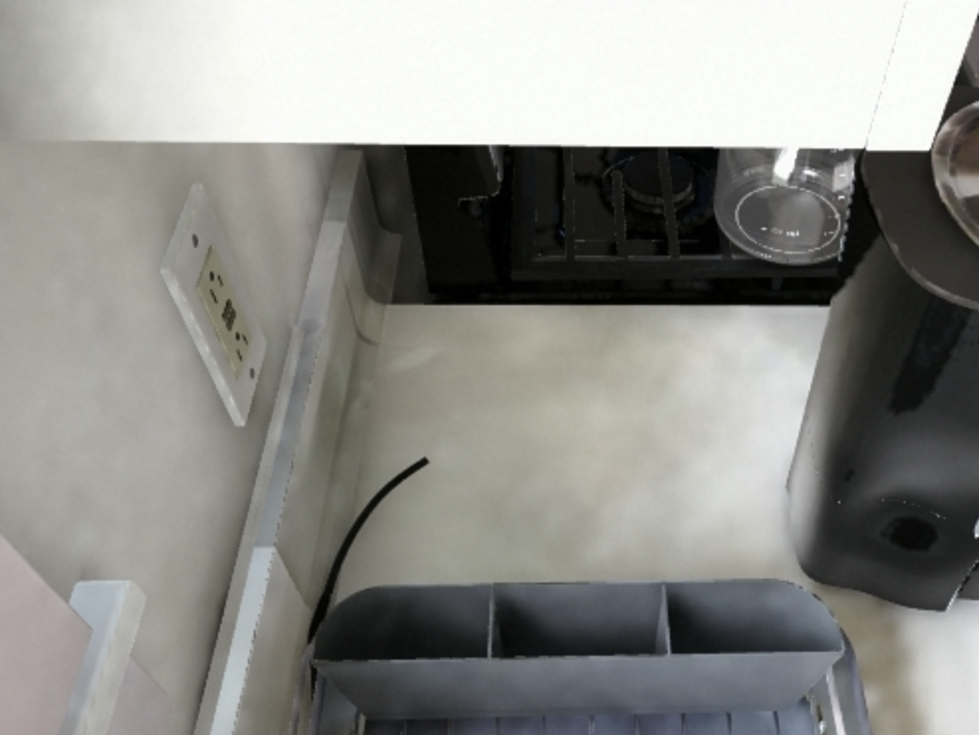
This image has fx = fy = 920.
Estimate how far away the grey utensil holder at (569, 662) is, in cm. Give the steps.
Real size ≈ 30.8 cm
Edge pixels: (311, 654), (843, 642)
Size in pixels = √((843 − 311)² + (654 − 642)²) = 532 px
Distance from the camera = focal length × real size / size in pixels = 920 × 30.8 / 532 = 53.3 cm
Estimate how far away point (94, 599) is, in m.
0.403
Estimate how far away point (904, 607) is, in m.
0.703
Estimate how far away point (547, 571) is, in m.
0.715
